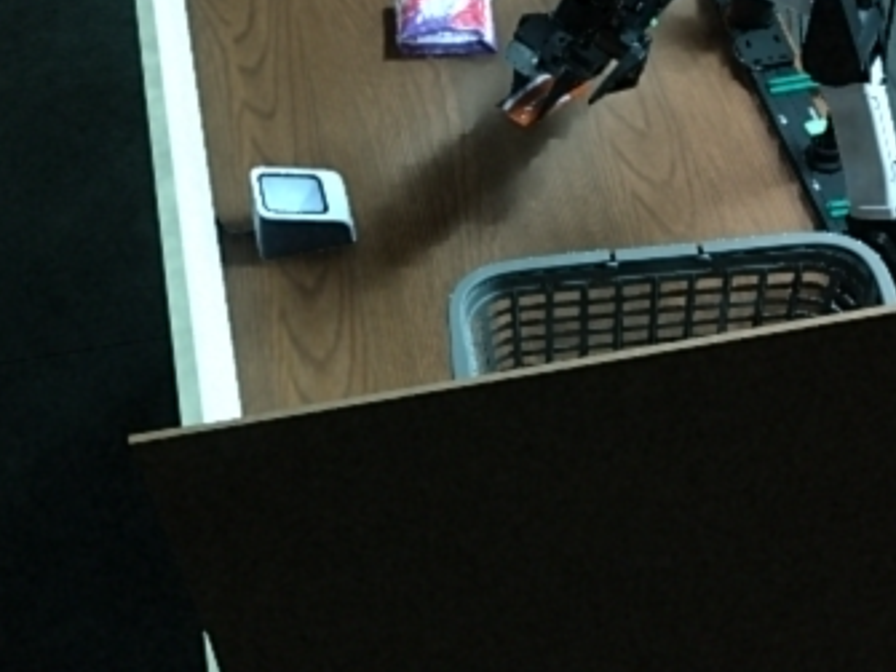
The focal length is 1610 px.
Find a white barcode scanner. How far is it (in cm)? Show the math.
Position in the image: (311, 199)
Endpoints: (293, 169), (308, 251)
Size in pixels = √((308 - 293)² + (251 - 169)²) = 83 px
Physical size ≈ 10.8 cm
Distance = focal length · physical size / size in pixels = 1610 · 10.8 / 83 = 209.5 cm
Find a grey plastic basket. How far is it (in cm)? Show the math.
Position in the image: (859, 266)
Endpoints: (449, 326), (874, 252)
Size in pixels = √((874 - 449)² + (326 - 252)²) = 431 px
Physical size ≈ 43.5 cm
Distance = focal length · physical size / size in pixels = 1610 · 43.5 / 431 = 162.5 cm
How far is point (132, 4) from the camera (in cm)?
362.2
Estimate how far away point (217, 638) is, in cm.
111.3
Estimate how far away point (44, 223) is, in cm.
319.2
